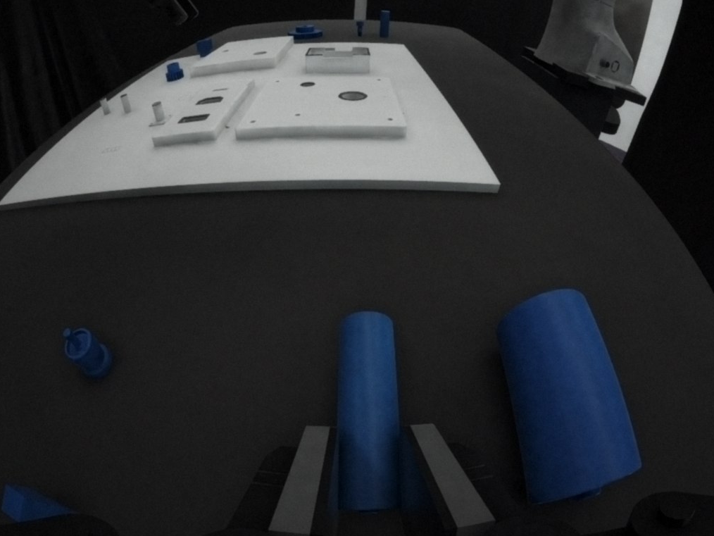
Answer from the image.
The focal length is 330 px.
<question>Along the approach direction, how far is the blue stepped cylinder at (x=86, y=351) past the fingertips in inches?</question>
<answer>roughly 1.1 in</answer>
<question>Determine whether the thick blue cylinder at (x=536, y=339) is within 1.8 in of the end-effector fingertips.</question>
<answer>no</answer>
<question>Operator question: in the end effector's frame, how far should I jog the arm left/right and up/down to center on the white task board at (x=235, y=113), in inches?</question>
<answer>left 3.7 in, up 6.7 in</answer>
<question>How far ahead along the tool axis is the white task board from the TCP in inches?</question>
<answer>roughly 6.4 in</answer>
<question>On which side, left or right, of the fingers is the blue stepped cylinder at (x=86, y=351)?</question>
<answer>left</answer>
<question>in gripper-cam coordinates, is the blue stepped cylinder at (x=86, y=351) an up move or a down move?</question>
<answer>up</answer>
